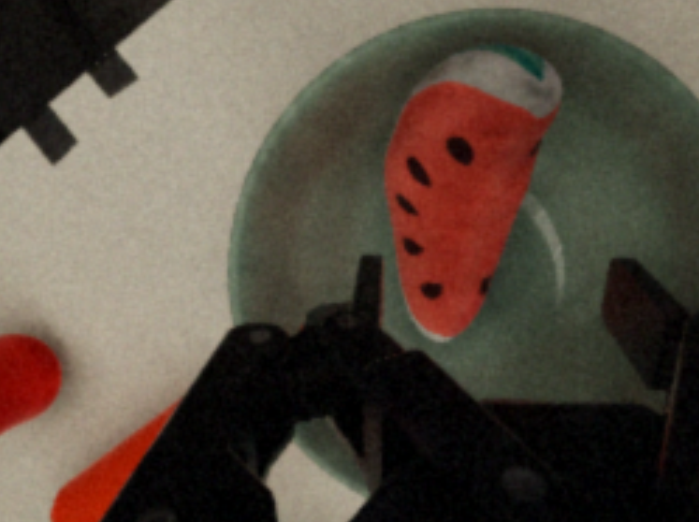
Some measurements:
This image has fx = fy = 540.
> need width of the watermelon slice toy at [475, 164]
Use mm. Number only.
52
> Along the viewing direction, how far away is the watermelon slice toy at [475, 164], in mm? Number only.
166
